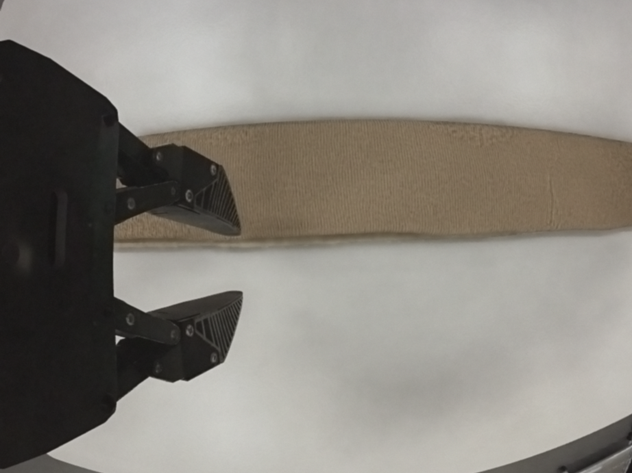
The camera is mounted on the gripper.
How should the jaws travel relative to themselves to get to the spot at pixel [398, 142]?
Right by 10.0 centimeters, then up by 8.3 centimeters, then forward by 3.4 centimeters
Are my finger tips less than 37 centimeters off from the spot at pixel [257, 428]? Answer yes or no.
Yes
What's the horizontal offset of the spot at pixel [232, 55] from the tool tip in this view?
Left by 2.3 centimeters
The spot at pixel [232, 55] — depth?
Approx. 22.8 centimeters
up or down in the cam view to aim at the spot at pixel [232, 55]
Up
